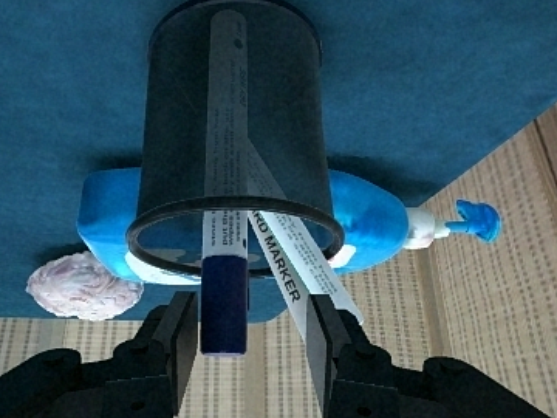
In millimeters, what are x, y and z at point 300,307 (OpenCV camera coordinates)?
(9, 42, 196)

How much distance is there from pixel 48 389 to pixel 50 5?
6.47 inches

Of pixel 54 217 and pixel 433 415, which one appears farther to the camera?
pixel 54 217

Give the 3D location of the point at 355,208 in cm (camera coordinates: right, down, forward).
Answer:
(5.0, 0.0, 30.3)

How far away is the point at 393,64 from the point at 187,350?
6.82 inches

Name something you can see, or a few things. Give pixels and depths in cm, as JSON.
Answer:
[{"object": "black pen cup", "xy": [197, 155], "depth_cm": 15.6}, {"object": "blue pump bottle", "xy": [365, 232], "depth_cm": 30.7}]

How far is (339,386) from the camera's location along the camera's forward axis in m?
0.088

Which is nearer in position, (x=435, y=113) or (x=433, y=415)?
(x=433, y=415)

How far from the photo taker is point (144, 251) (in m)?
0.192

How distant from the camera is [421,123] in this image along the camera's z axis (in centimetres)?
28.3

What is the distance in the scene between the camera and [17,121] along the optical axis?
0.860 ft

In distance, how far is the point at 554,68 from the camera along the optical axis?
0.795 feet

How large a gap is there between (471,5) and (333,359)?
0.166 meters

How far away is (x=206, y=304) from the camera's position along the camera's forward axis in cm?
14.3

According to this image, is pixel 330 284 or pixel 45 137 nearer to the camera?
pixel 330 284

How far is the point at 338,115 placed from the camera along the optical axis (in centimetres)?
27.1

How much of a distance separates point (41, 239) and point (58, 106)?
0.245 m

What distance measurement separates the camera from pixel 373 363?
0.350 feet
